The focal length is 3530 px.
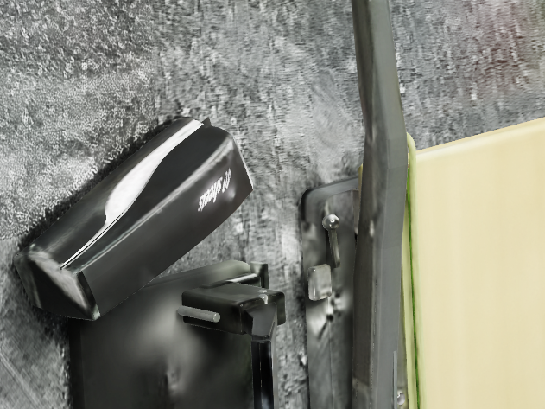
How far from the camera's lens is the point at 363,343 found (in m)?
2.293

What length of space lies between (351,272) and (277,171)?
0.085 m

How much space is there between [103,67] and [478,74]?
33.7 centimetres

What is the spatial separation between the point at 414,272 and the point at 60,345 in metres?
0.258

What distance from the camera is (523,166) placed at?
237.0cm

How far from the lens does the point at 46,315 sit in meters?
2.163

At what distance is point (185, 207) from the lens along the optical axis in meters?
2.136

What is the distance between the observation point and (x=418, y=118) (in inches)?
93.26

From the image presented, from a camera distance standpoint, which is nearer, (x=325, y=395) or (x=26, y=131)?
(x=26, y=131)

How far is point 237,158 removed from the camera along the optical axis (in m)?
2.170

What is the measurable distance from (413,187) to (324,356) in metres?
0.127

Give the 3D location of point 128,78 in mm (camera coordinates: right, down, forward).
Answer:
(-89, -78, 2186)

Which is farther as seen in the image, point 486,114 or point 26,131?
point 486,114

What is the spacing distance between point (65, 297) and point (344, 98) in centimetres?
29.3

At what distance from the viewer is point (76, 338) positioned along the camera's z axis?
2.169 m

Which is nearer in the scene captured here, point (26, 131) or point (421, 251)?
point (26, 131)

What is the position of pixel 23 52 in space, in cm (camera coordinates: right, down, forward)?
(-15.0, -9.1, 212.6)

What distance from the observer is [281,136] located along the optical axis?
2.283 m

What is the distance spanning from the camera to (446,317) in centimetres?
233.5

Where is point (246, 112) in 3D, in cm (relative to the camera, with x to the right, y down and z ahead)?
(-1.7, -5.9, 225.9)

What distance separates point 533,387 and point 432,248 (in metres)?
0.148
